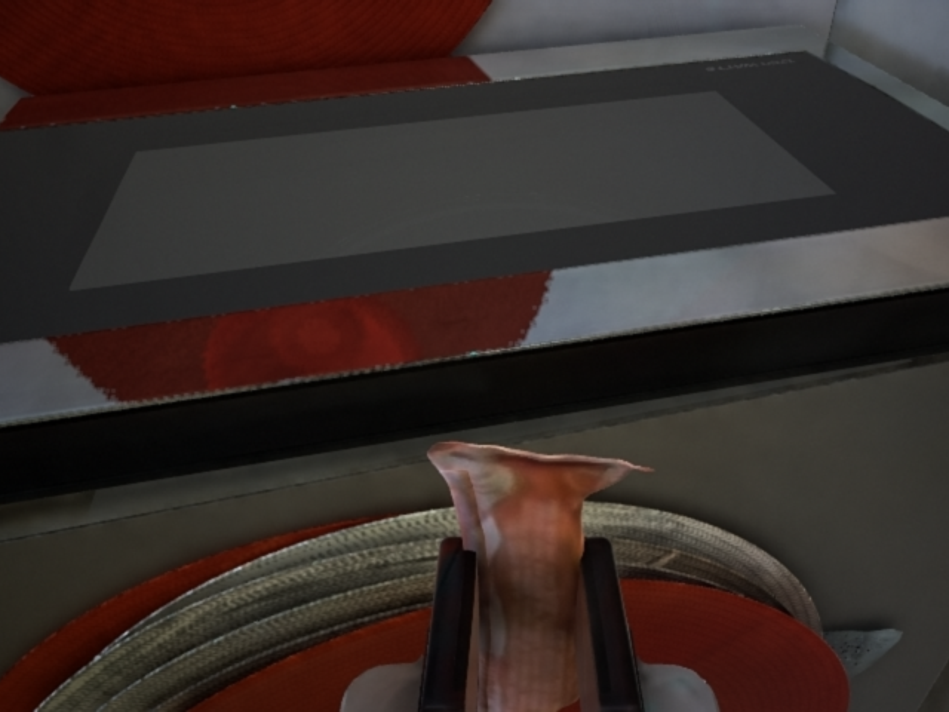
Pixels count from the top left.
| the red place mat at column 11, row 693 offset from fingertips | 7.3 inches left, 5.2 inches down and 2.6 inches forward |
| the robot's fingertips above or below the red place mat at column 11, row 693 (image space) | above |
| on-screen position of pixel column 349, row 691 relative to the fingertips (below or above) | below |
